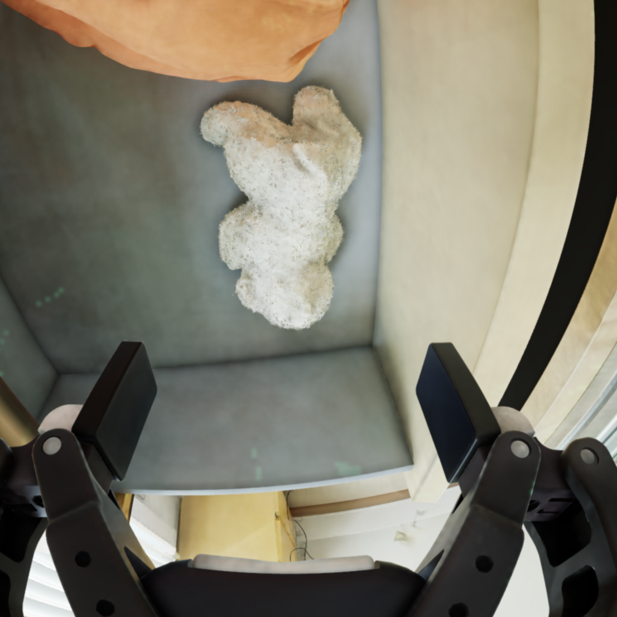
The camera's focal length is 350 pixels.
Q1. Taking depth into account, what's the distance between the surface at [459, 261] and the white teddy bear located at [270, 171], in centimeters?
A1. 12.2 cm

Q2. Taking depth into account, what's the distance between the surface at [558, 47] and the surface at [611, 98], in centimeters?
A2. 10.9 cm

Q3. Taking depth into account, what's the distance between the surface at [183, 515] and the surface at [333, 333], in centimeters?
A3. 146.6 cm

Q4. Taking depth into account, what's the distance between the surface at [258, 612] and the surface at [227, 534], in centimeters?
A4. 159.3 cm

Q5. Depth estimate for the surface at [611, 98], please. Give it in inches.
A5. 4.8 in

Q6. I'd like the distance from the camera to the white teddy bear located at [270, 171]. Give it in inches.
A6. 7.9 in

